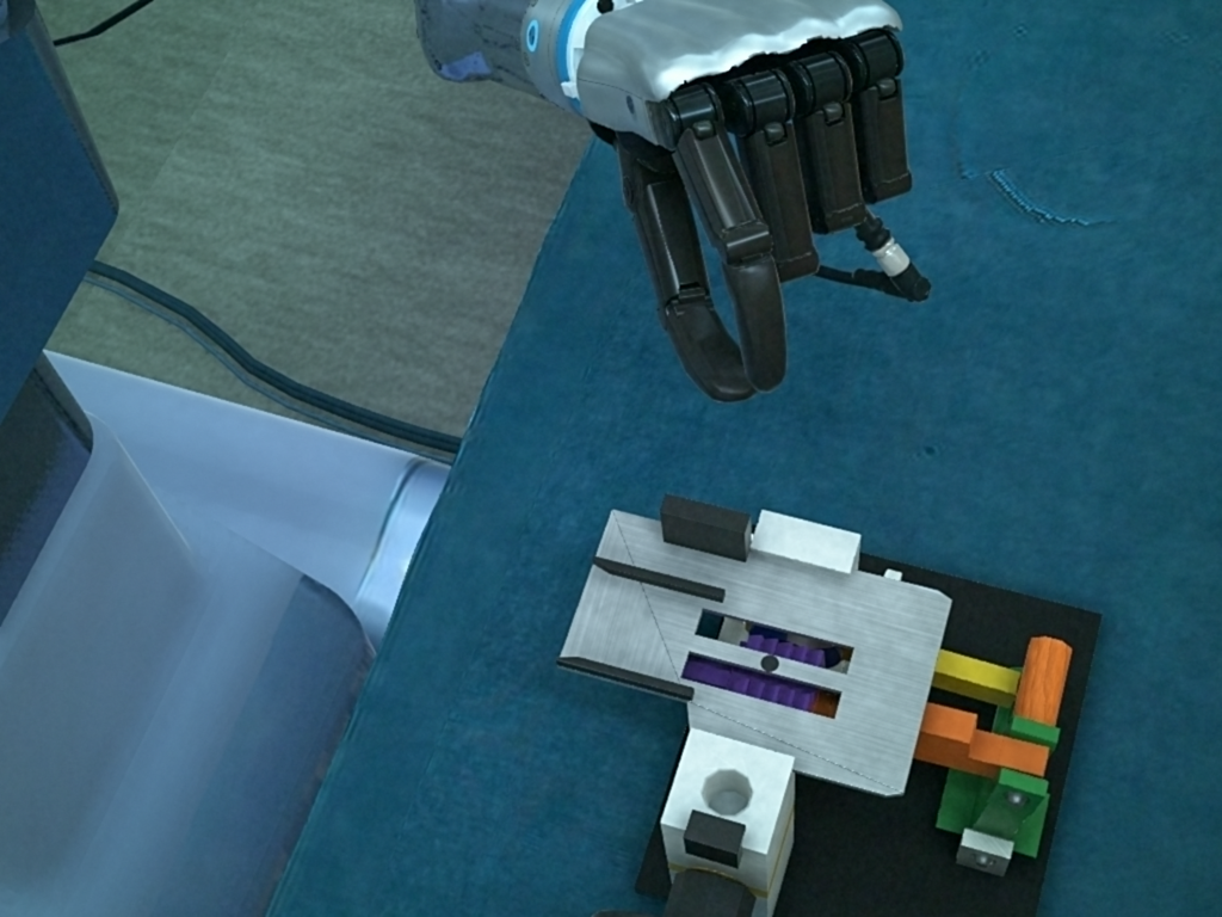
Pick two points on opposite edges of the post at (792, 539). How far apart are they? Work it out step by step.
Actual span ≈ 4.2 cm
Edges: (755, 530), (859, 557)
Apparent span = √((859 - 755)² + (557 - 530)²) = 107 px
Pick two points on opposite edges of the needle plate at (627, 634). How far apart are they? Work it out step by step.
Actual span ≈ 13.9 cm
Edges: (590, 569), (925, 705)
Apparent span = √((925 - 590)² + (705 - 569)²) = 362 px
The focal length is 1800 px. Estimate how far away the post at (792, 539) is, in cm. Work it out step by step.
Depth = focal length · actual span / apparent span = 1800 · 4.2 / 107 = 70.7 cm
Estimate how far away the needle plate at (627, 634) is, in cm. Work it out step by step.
Depth = focal length · actual span / apparent span = 1800 · 13.9 / 362 = 69.1 cm
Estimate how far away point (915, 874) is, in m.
0.74
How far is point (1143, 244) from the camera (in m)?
0.89
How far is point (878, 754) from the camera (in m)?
0.66
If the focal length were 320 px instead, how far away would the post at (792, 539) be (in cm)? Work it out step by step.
Depth = focal length · actual span / apparent span = 320 · 4.2 / 107 = 12.6 cm
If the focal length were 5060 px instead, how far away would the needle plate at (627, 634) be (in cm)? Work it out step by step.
Depth = focal length · actual span / apparent span = 5060 · 13.9 / 362 = 194.3 cm
